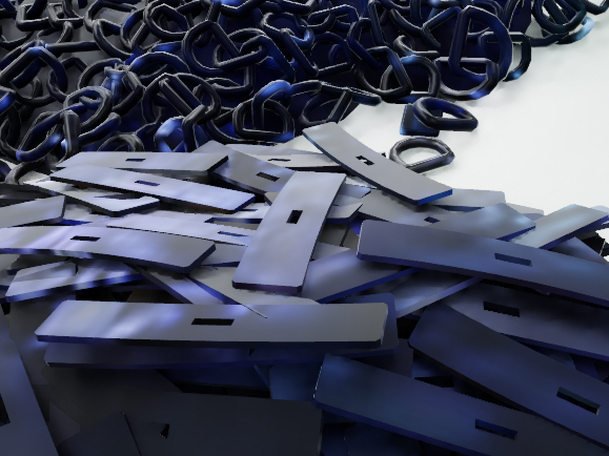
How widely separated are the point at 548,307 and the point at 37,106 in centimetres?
32.0

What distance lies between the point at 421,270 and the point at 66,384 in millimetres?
111

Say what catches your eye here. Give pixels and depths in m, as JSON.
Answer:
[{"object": "blue-grey slotted strip", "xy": [98, 244], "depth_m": 0.247}]

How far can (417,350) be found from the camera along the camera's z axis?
214 millimetres

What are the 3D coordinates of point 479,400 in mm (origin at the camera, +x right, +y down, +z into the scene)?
(48, 47, 204)

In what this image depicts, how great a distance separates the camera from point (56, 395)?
21.8 centimetres

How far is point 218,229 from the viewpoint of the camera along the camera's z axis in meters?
0.265

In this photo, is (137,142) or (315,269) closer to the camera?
(315,269)

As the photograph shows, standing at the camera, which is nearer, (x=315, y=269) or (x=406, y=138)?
(x=315, y=269)

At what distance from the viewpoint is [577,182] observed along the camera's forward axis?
1.231ft

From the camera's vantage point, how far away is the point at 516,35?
1.508 feet

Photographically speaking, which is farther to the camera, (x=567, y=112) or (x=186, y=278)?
(x=567, y=112)

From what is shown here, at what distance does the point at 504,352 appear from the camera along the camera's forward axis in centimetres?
21.7

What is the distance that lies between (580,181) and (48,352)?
0.890 ft

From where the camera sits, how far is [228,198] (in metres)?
0.297

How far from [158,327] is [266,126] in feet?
0.790

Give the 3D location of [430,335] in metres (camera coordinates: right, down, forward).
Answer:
(0.037, 0.031, 0.218)

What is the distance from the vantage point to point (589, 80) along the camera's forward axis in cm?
46.1
